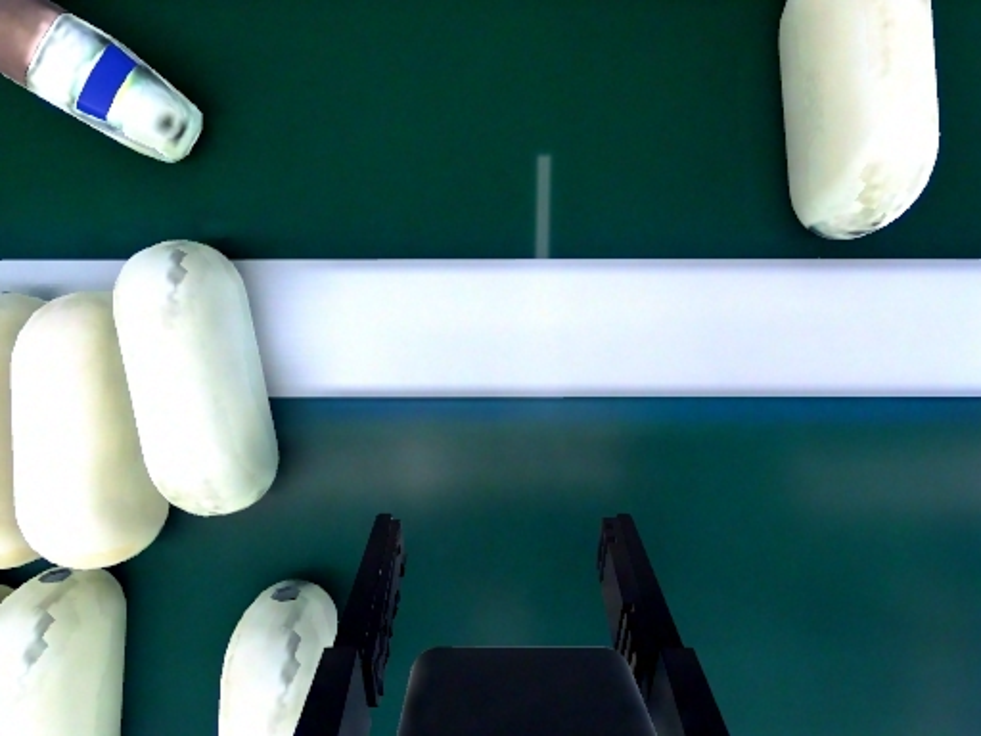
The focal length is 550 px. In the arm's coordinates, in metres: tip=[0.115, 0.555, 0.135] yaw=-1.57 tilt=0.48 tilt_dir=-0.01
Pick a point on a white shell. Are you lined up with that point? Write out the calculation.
White shell: pixel (159, 288)
Spot straight below the gripper: (498, 475)
Error right in the image ≈ -0.103 m
Error up in the image ≈ 0.066 m
Image right, in the arm's axes = (cos(yaw), sin(yaw)) = (cos(-1.57), sin(-1.57)) = (0.001, -1.000)
Image up, in the arm's axes = (-sin(yaw), cos(yaw)) = (1.000, 0.001)
Move = error right × image right + error up × image up = -0.103 × (0.001, -1.000) + 0.066 × (1.000, 0.001) = (0.066, 0.103) m
Target = tip + move = (0.115, 0.555) + (0.066, 0.103) = (0.181, 0.658) m
Length of the move = √(0.066² + 0.103²) = 0.122 m
Lined up (within 0.02 m)? 0.122 ≥ 0.02, so no
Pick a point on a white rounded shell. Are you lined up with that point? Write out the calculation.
White rounded shell: pixel (861, 52)
Spot straight below the gripper: (498, 475)
Error right in the image ≈ 0.109 m
Error up in the image ≈ 0.138 m
Image right, in the arm's axes = (cos(yaw), sin(yaw)) = (cos(-1.57), sin(-1.57)) = (0.001, -1.000)
Image up, in the arm's axes = (-sin(yaw), cos(yaw)) = (1.000, 0.001)
Move = error right × image right + error up × image up = 0.109 × (0.001, -1.000) + 0.138 × (1.000, 0.001) = (0.138, -0.109) m
Target = tip + move = (0.115, 0.555) + (0.138, -0.109) = (0.253, 0.446) m
Length of the move = √(0.138² + (-0.109)²) = 0.176 m
Lined up (within 0.02 m)? 0.176 ≥ 0.02, so no
